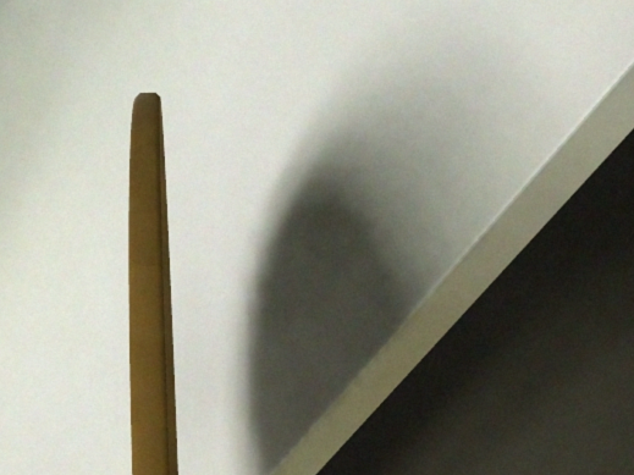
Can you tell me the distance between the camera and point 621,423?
1.143ft

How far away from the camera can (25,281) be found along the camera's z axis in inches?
10.47

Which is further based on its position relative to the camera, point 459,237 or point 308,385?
point 308,385

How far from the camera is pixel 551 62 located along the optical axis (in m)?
0.154

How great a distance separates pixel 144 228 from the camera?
87 mm

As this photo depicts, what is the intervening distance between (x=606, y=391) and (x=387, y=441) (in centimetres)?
10.5

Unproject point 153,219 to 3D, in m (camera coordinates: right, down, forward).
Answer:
(-0.016, -0.002, 0.088)

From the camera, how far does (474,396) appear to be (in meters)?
0.391

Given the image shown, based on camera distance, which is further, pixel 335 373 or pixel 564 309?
pixel 564 309

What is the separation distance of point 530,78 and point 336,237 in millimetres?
48

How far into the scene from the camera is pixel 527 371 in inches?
14.80

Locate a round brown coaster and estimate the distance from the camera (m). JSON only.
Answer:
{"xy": [144, 172], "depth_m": 0.093}

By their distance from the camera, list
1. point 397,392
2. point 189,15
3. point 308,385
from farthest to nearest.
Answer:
point 397,392
point 189,15
point 308,385

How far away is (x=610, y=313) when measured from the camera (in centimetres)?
35.5

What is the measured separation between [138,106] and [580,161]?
0.273 ft

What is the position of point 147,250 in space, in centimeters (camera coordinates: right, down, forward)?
(-1.6, 0.1, 8.6)

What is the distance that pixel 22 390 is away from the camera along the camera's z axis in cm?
26.1
